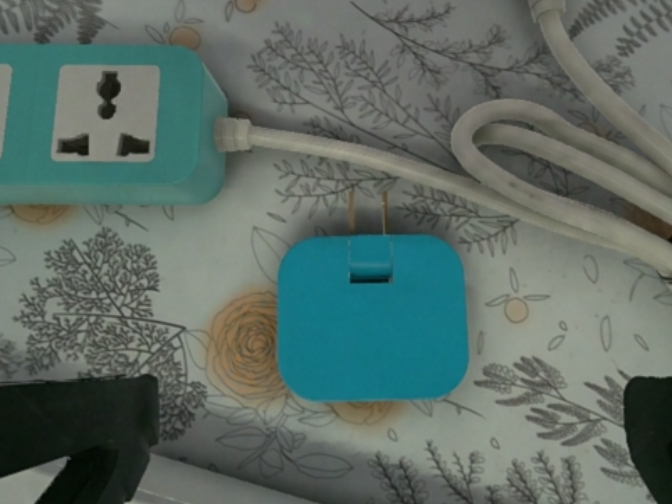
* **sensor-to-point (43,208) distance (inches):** 7.1
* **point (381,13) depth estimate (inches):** 7.3
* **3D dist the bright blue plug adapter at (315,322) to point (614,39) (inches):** 6.7
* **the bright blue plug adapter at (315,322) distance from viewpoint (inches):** 6.2
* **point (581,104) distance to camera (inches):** 7.1
